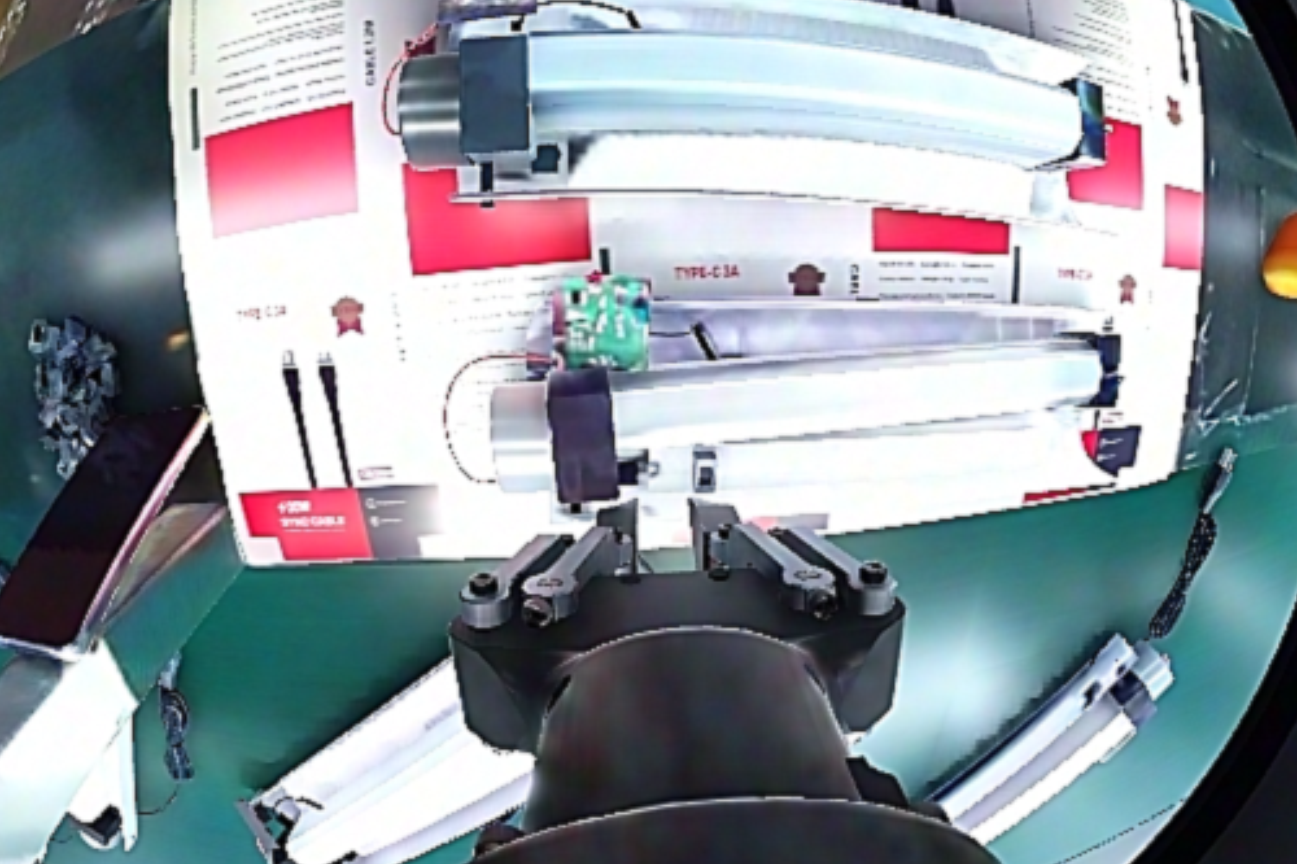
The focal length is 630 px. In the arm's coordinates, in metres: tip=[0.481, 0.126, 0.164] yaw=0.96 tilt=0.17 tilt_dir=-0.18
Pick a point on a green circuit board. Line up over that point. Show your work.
Green circuit board: at (582, 330)
Where the gripper would land: (647, 440)
Gap right in the picture ≈ -0.027 m
Gap up in the picture ≈ 0.057 m
Picture right, in the arm's axes = (cos(yaw), sin(yaw)) = (cos(0.96), sin(0.96)) = (0.574, 0.819)
Picture up, in the arm's axes = (-sin(yaw), cos(yaw)) = (-0.819, 0.574)
Move = gap right · picture right + gap up · picture up = -0.027 · (0.574, 0.819) + 0.057 · (-0.819, 0.574) = (-0.062, 0.011) m
Target = tip + move = (0.481, 0.126) + (-0.062, 0.011) = (0.419, 0.137) m
Length of the move = √((-0.062)² + 0.011²) = 0.063 m
Already lined up (within 0.02 m)? 0.063 ≥ 0.02, so no
